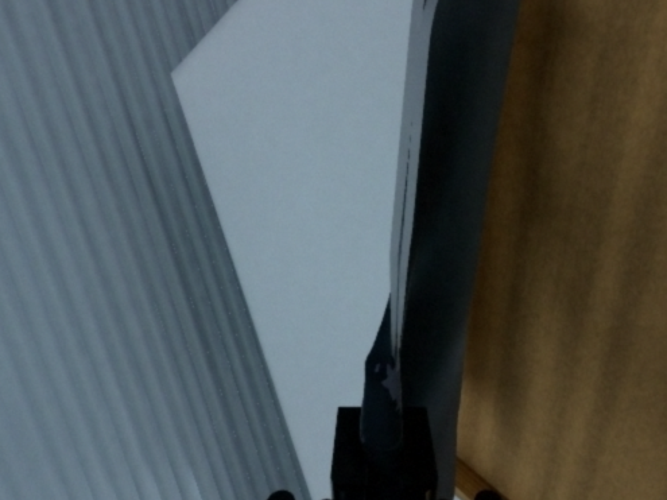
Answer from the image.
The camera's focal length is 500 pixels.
**Tell me the distance from the camera to the dark rectangular sheet at pixel (438, 267).
(A) 14 millimetres
(B) 29 millimetres
(C) 61 millimetres
(D) 127 millimetres**
D

**Let me know the depth of the surface at (435, 278).
(A) 218 millimetres
(B) 129 millimetres**
B

**What's the distance from my viewpoint to the surface at (483, 163)?
(A) 136 millimetres
(B) 80 millimetres**
A

**In the actual world, the surface at (435, 278) is how far from the dark rectangular sheet at pixel (438, 267)?**
3 millimetres

